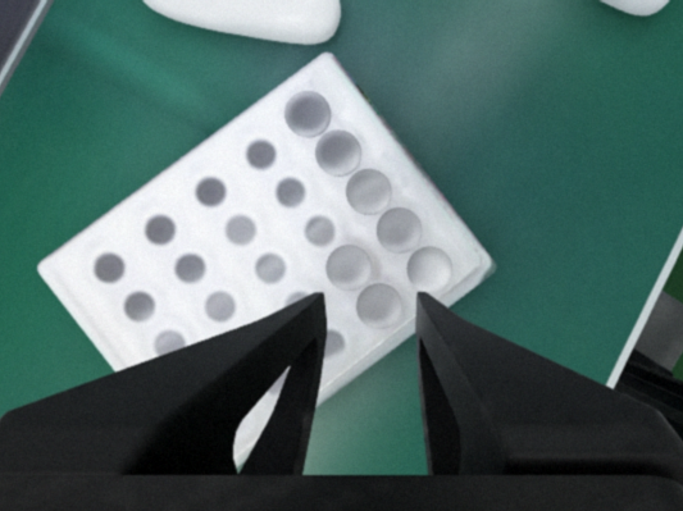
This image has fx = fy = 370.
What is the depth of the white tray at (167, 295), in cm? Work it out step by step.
Actual size ≈ 12.5 cm
Opposite edges: (182, 156), (352, 380)
Apparent size = √((352 - 182)² + (380 - 156)²) = 281 px
Distance = focal length · actual size / apparent size = 370 · 12.5 / 281 = 16.5 cm
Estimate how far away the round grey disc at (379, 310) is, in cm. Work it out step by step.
Actual size ≈ 2.0 cm
Opposite edges: (379, 283), (379, 329)
Apparent size = 329 - 283 = 46 px
Distance = focal length · actual size / apparent size = 370 · 2.0 / 46 = 16.1 cm
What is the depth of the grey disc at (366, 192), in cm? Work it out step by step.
Actual size ≈ 2.0 cm
Opposite edges: (345, 192), (391, 192)
Apparent size = 391 - 345 = 46 px
Distance = focal length · actual size / apparent size = 370 · 2.0 / 46 = 16.1 cm
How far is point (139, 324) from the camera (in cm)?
16.0
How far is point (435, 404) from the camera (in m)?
0.092
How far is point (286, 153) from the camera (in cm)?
16.1
